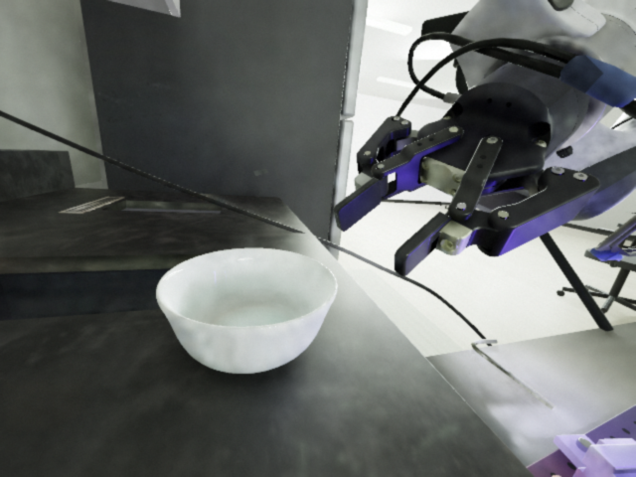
1. The white bowl @ 218,321 to pixel 384,147, how far, in inches?
7.4
2. How far is the white bowl @ 218,321 from where the picture was taken, in inches?
7.8
3. What distance is pixel 407,180 from the camera at, in inches?
7.1
4. What's the extra depth of pixel 384,147 beyond pixel 91,429, in inches?
2.9
